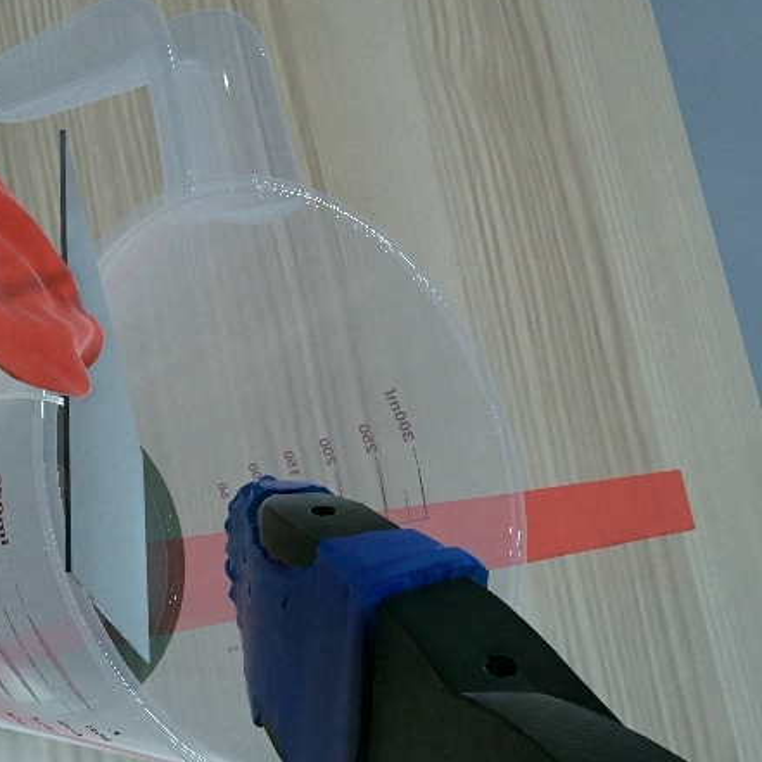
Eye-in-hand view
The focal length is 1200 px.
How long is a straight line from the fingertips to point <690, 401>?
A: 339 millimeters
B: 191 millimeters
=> A
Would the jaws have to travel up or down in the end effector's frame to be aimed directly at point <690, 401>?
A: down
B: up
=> A
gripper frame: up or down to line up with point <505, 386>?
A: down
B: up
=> A
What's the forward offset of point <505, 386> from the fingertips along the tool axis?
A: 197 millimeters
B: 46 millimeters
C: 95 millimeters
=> A
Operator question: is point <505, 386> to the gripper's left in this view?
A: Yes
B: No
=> B
